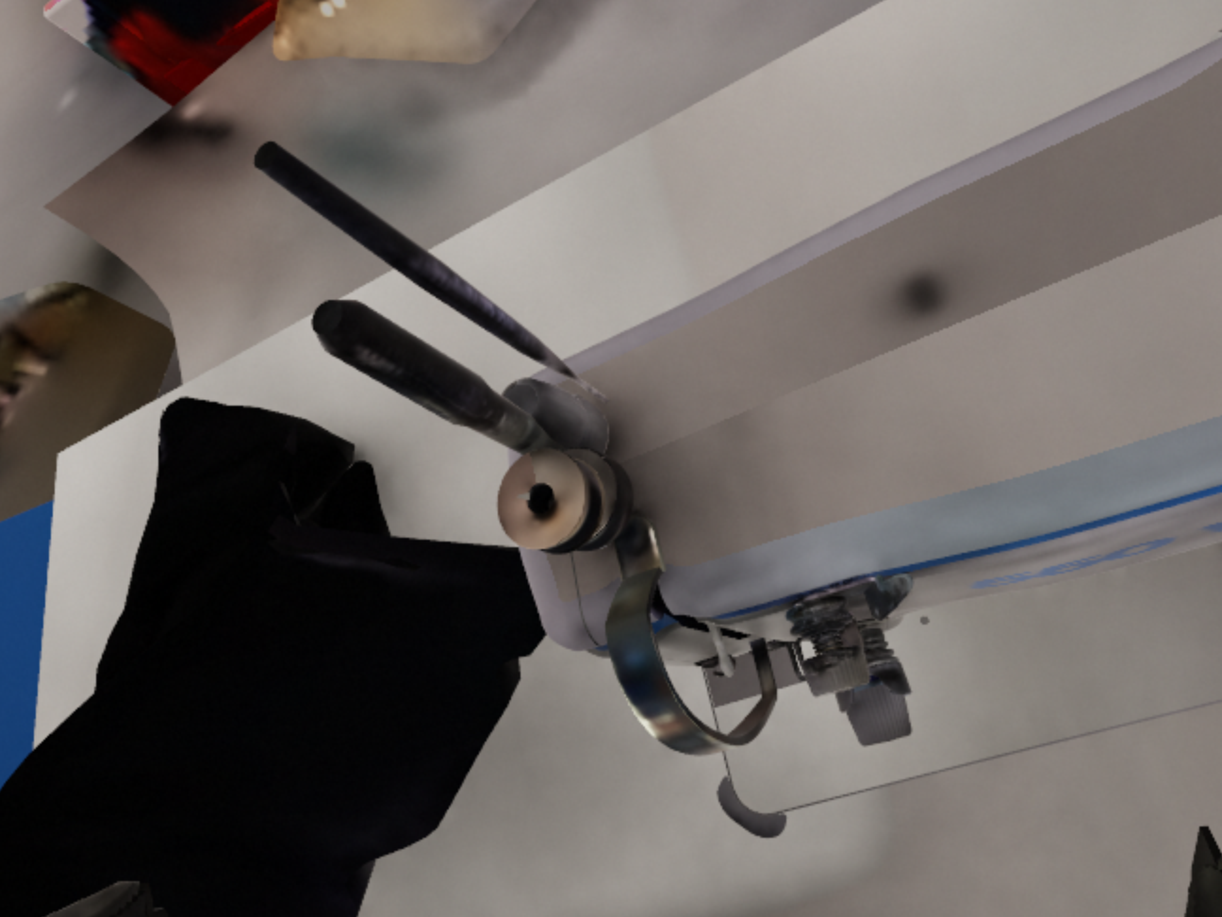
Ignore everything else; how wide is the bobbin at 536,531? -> Around 2.4 cm across.
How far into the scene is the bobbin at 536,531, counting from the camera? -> I'd say 17.4 cm.
